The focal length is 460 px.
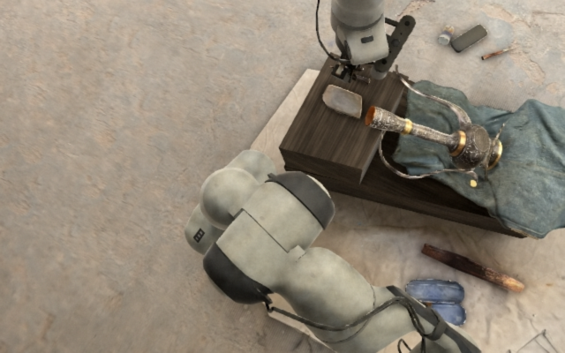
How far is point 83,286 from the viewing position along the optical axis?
1.367 metres

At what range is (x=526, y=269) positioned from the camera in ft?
4.040

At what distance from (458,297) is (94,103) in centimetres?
126.8

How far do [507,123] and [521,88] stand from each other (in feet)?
1.145

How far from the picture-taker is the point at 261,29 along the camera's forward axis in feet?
4.937

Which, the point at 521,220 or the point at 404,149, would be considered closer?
the point at 521,220

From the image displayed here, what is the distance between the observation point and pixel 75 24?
1597 millimetres

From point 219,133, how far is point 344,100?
1.674 ft

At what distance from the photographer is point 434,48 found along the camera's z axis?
1417 mm

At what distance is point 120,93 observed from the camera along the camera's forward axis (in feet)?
4.951

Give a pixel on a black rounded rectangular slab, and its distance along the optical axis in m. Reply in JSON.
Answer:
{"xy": [468, 41], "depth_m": 1.394}

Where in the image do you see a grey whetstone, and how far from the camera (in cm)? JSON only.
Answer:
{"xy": [338, 97], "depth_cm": 106.1}

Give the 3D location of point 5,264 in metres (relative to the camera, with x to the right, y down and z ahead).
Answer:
(-0.858, 0.272, 1.413)

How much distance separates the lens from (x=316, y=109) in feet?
3.507

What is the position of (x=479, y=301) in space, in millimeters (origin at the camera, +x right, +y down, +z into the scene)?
(531, 336, 1226)

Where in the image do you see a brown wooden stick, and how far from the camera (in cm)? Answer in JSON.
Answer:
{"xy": [476, 272], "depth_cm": 121.5}

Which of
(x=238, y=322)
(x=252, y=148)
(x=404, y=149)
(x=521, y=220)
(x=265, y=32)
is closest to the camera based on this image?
(x=521, y=220)

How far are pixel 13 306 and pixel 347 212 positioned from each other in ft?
3.423

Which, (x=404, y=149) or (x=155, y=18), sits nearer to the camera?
(x=404, y=149)

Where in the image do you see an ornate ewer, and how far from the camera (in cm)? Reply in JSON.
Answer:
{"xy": [475, 144], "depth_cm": 99.7}

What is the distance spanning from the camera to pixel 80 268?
1381mm
